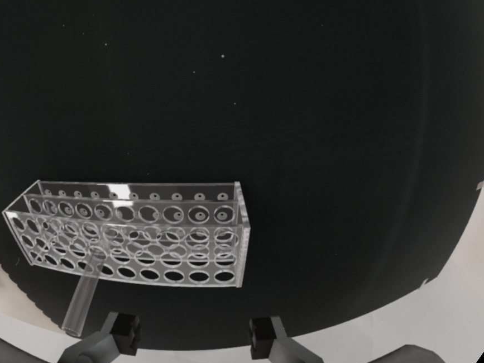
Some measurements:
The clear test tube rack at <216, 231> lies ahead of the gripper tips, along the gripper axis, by eight centimetres.
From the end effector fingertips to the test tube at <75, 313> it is ten centimetres.
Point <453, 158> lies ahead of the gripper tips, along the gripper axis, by fourteen centimetres.
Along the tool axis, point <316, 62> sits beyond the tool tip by eleven centimetres.
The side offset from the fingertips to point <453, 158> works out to forty-two centimetres right.
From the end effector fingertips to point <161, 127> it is seventeen centimetres.
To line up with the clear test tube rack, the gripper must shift right.
